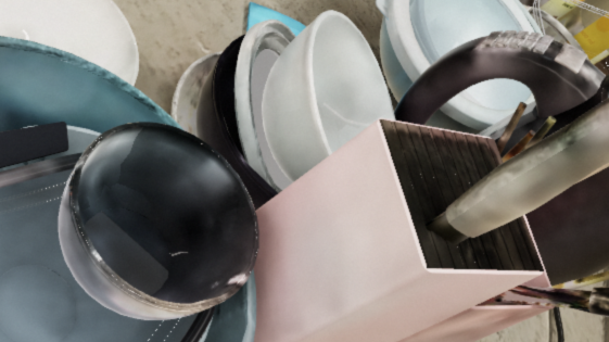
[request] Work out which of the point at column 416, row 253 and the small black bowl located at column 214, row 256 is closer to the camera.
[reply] point at column 416, row 253
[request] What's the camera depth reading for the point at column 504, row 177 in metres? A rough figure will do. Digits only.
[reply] 0.38
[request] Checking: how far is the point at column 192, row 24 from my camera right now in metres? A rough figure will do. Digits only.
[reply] 0.74
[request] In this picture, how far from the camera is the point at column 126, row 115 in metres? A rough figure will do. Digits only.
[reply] 0.52
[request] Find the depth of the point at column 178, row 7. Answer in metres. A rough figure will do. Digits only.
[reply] 0.74
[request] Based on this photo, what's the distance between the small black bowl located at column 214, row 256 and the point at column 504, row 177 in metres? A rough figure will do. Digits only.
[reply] 0.18
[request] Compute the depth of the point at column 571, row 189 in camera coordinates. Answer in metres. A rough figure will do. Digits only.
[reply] 0.61
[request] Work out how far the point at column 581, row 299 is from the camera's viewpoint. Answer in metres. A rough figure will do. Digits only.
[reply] 0.55
